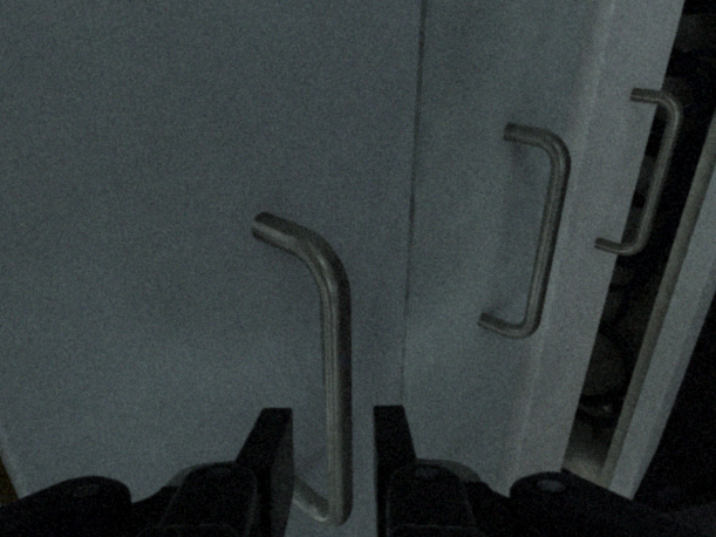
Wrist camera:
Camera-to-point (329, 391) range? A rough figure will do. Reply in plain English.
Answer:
Looks like 14 cm.
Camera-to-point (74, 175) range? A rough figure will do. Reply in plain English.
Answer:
Looks like 10 cm.
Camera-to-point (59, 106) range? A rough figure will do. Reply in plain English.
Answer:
Looks like 10 cm.
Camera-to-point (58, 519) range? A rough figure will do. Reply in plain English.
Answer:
Looks like 7 cm.
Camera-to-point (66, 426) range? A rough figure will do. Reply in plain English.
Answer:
Looks like 12 cm.
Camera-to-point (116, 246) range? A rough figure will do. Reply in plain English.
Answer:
Looks like 11 cm.
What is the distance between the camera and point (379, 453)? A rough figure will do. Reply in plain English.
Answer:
Its depth is about 10 cm.
